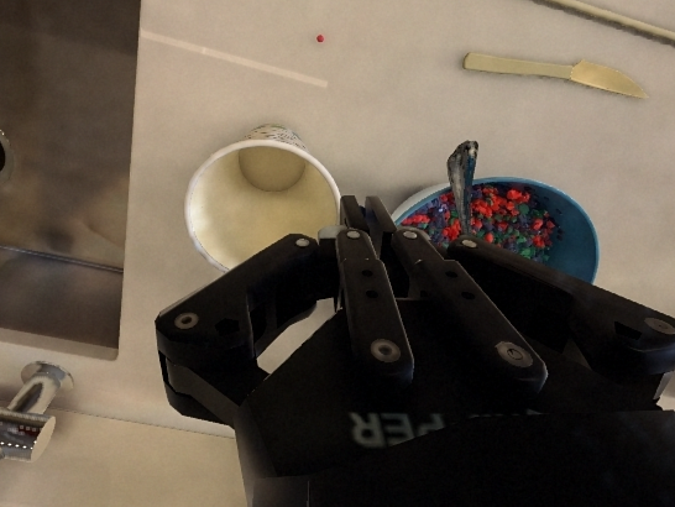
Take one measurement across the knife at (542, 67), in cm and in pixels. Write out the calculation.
Real span ≈ 13.4 cm
Endpoints: (466, 54), (635, 83)
Span in the image = sqrt((635 - 466)^2 + (83 - 54)^2) = 171 px
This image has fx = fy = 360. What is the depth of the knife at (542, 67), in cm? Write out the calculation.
Depth = focal length * real span / span in the image = 360 * 13.4 / 171 = 28.2 cm
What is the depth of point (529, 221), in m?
0.276
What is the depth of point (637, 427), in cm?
3.9
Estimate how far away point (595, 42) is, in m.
0.264
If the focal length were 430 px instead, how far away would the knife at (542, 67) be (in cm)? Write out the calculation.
Depth = focal length * real span / span in the image = 430 * 13.4 / 171 = 33.7 cm
